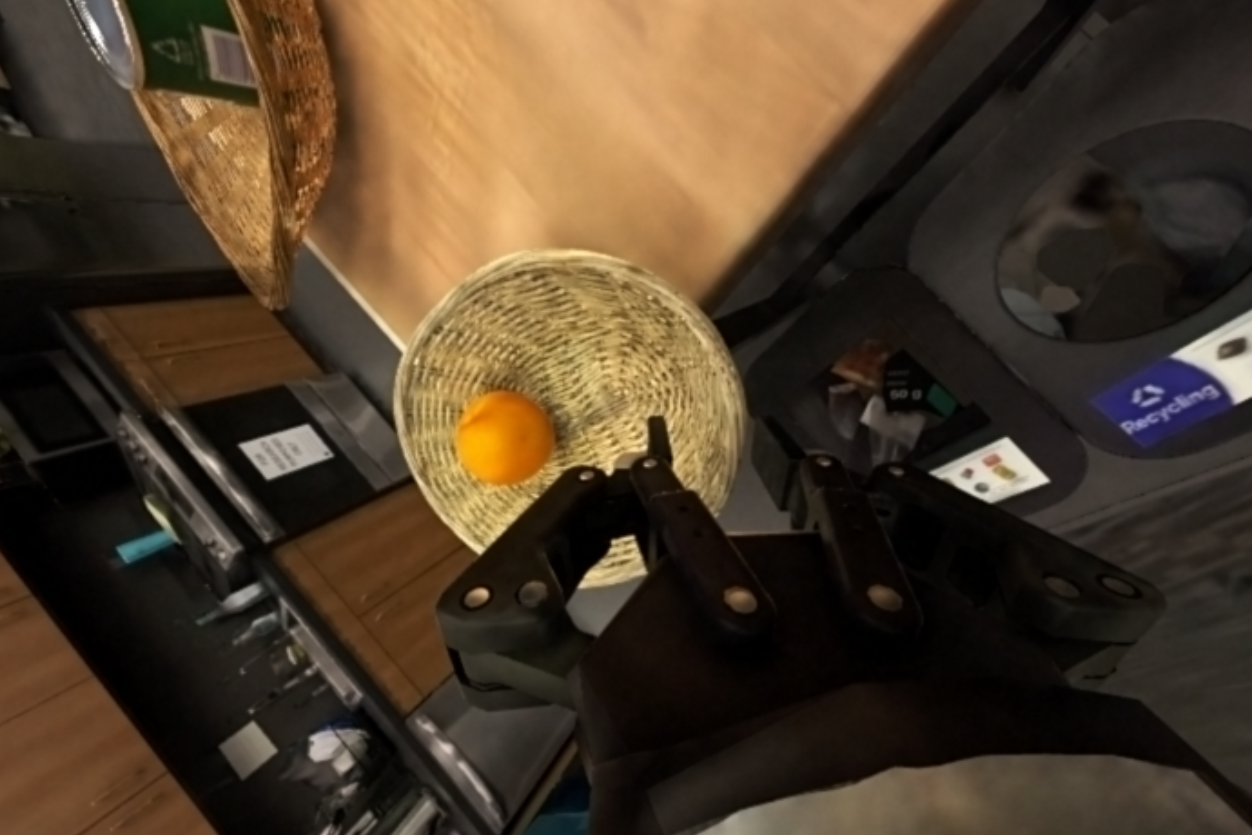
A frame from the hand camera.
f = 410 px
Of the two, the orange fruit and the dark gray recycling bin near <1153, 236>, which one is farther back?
dark gray recycling bin
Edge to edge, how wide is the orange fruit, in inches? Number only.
2.1
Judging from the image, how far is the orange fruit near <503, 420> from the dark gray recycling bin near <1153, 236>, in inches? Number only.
38.7
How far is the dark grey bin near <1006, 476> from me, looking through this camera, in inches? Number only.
21.0
